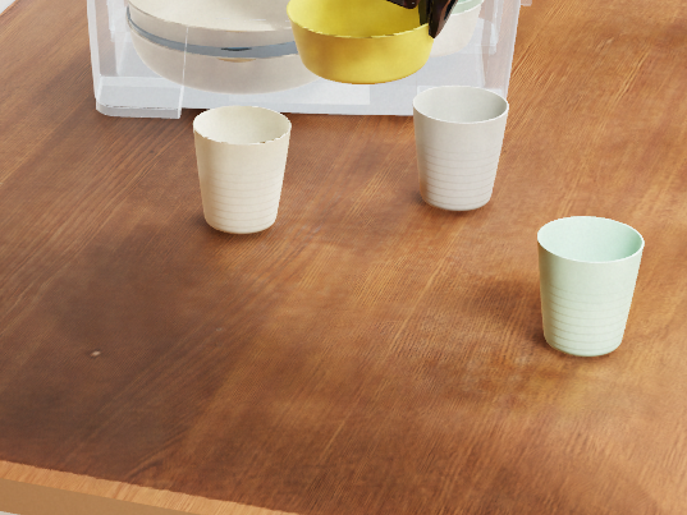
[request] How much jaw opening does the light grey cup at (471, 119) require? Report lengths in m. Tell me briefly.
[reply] Just about 0.07m.
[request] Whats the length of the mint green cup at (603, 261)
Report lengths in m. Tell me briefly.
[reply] Probably 0.10m.
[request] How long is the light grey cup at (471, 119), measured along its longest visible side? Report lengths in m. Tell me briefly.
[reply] Around 0.10m, longest side.
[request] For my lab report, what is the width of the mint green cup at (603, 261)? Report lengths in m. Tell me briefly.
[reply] Maybe 0.07m.
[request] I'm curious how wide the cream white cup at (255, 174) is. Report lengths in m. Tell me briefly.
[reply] Best guess: 0.07m.
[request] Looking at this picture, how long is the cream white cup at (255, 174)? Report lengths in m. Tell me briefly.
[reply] 0.10m end to end.
